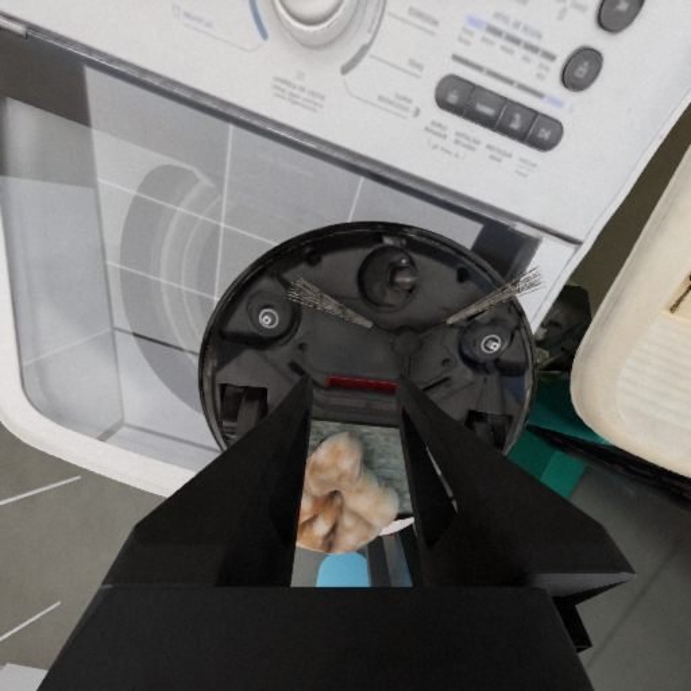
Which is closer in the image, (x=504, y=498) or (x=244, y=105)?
(x=504, y=498)

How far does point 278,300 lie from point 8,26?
292 mm

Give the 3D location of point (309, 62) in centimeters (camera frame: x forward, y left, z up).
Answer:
(18.2, 2.7, 21.4)

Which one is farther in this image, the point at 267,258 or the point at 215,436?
the point at 215,436

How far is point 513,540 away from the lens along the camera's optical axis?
0.041m

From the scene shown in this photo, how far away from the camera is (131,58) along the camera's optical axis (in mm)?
187

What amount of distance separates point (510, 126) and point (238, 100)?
217 mm

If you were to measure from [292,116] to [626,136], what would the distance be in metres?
0.266

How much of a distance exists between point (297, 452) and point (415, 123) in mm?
253

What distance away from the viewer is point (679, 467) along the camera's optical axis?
258 millimetres

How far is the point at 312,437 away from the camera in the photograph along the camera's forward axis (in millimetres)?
210

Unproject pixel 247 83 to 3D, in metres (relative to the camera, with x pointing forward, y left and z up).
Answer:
(0.190, 0.077, 0.207)

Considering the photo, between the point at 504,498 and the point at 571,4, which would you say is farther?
the point at 571,4

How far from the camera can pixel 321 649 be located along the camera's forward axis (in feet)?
0.107

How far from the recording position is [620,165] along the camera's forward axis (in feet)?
0.650

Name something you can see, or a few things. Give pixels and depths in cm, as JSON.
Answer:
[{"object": "washing machine button", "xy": [455, 100], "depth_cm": 18.5}, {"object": "black side brush", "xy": [410, 347], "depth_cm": 17.6}]

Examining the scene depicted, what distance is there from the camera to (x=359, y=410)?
205 millimetres

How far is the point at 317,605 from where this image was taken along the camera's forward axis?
35 millimetres
